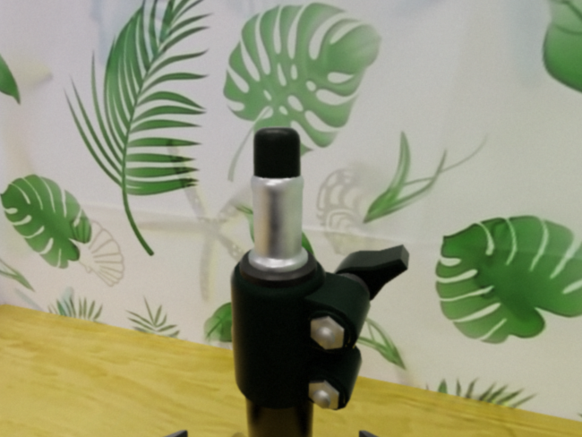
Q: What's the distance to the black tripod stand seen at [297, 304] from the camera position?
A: 0.069 meters
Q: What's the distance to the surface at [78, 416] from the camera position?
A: 0.338 meters
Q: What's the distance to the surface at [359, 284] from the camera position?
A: 0.077 meters
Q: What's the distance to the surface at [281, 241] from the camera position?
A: 0.071 meters
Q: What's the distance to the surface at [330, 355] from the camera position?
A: 0.078 meters
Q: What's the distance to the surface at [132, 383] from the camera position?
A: 0.381 meters
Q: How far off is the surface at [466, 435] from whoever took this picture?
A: 0.318 meters
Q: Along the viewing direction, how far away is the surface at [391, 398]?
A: 0.360 meters
